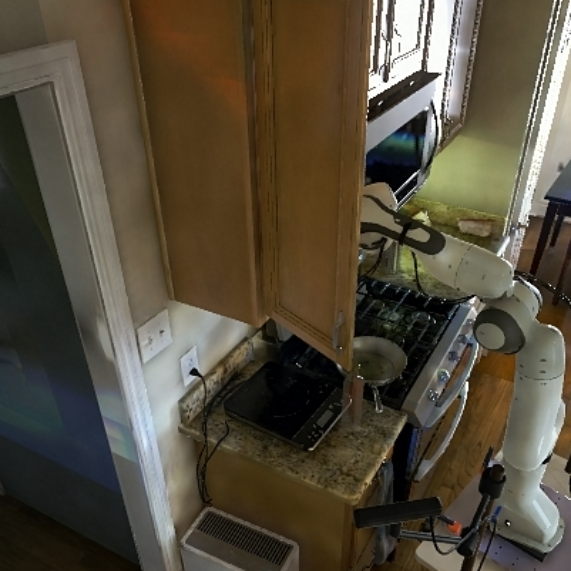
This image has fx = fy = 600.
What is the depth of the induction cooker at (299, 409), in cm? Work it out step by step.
Actual size ≈ 35.5 cm
Edge pixels: (243, 383), (333, 425)
Apparent size = √((333 - 243)² + (425 - 383)²) = 99 px
Depth = focal length × actual size / apparent size = 600 × 35.5 / 99 = 215.2 cm
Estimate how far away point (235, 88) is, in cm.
129.9
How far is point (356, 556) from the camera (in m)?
2.123
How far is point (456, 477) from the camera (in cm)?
302.0
